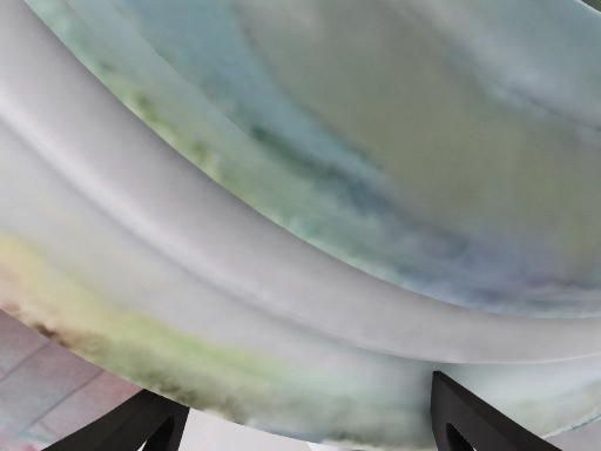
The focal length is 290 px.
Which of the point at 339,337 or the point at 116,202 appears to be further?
the point at 339,337

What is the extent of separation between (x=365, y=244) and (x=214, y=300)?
0.139 ft

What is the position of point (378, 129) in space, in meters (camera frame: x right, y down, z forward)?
(0.015, -0.018, 0.055)

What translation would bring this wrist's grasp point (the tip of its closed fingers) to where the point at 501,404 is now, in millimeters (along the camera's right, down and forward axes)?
(68, 10, 3)

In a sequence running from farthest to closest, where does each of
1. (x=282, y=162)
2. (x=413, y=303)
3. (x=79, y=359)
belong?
(x=79, y=359) > (x=413, y=303) > (x=282, y=162)

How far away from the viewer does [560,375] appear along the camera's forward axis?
0.108 meters

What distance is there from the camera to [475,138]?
0.061 meters

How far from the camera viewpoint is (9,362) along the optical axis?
0.552m

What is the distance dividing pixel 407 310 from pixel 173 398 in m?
0.065

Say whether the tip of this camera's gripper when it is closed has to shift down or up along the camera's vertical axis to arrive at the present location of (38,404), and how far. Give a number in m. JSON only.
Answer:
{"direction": "down", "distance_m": 0.298}

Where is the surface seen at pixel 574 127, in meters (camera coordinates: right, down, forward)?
(0.064, -0.023, 0.068)

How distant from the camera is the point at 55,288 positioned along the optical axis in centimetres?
6.8

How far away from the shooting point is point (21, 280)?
66 millimetres

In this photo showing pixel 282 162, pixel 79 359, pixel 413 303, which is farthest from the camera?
pixel 79 359

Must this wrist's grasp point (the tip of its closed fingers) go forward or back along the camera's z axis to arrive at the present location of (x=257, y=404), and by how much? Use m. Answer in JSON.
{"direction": "back", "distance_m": 0.019}

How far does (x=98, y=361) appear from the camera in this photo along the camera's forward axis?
0.071 meters

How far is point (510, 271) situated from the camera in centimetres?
6.5

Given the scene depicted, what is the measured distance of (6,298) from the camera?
6.5 cm

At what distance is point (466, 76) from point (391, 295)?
51 mm

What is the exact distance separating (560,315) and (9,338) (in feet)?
2.629

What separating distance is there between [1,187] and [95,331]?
0.039 meters

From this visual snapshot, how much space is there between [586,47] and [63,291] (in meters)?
0.130

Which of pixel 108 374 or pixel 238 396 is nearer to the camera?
pixel 238 396

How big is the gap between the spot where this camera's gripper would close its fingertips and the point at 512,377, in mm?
72

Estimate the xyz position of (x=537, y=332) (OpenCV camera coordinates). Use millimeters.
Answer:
(67, 31, 83)

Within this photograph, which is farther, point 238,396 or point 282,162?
point 238,396

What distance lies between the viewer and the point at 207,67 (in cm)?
4.7
